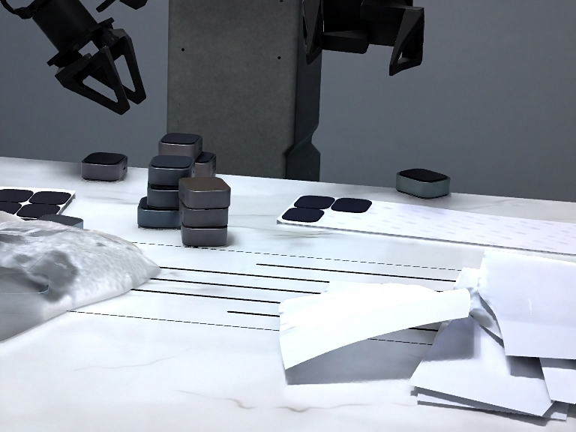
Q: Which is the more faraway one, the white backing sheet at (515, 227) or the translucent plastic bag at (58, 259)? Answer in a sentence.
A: When the white backing sheet at (515, 227) and the translucent plastic bag at (58, 259) are compared by camera distance, the farther is the white backing sheet.
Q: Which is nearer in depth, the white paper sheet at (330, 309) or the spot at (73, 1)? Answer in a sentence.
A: In the depth comparison of the white paper sheet at (330, 309) and the spot at (73, 1), the closer one is the white paper sheet at (330, 309).
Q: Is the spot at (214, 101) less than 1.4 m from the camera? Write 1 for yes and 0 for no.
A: 0
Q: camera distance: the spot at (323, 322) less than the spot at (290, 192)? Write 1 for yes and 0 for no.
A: 1
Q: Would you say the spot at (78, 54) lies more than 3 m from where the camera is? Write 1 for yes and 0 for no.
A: 0
